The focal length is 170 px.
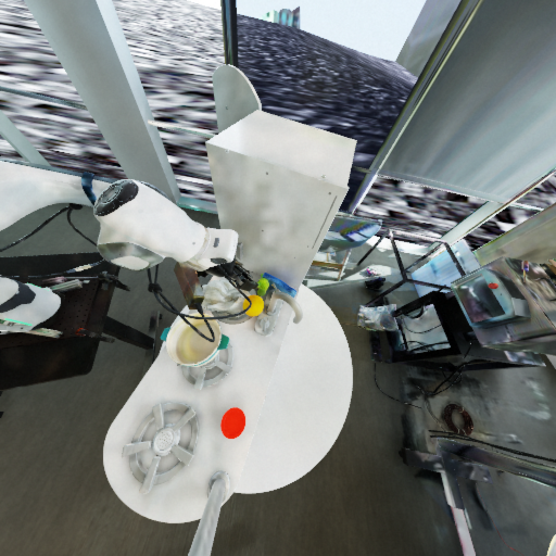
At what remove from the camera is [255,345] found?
1.646 ft

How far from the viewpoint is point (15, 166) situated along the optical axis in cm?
27.0

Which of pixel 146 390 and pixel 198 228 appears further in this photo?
pixel 146 390

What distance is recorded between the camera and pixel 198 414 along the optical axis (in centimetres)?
40.4

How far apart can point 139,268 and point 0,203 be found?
0.647 ft

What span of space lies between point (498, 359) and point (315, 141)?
5.552ft

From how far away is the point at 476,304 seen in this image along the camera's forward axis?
1011 millimetres

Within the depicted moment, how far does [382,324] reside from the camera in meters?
1.724

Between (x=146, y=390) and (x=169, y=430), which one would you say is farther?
(x=146, y=390)

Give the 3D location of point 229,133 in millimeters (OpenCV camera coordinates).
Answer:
(-102, -307, 364)

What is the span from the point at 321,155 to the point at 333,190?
0.367ft

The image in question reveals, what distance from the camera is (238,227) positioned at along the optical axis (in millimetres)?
478

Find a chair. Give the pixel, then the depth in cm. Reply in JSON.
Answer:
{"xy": [356, 231], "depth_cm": 138.4}

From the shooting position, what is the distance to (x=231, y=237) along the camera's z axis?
13.18 inches

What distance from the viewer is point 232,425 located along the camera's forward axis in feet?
1.193

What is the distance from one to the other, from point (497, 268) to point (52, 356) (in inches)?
87.63

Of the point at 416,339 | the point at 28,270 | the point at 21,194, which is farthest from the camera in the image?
the point at 416,339

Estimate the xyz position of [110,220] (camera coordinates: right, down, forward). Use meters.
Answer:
(-0.228, -0.078, 0.234)
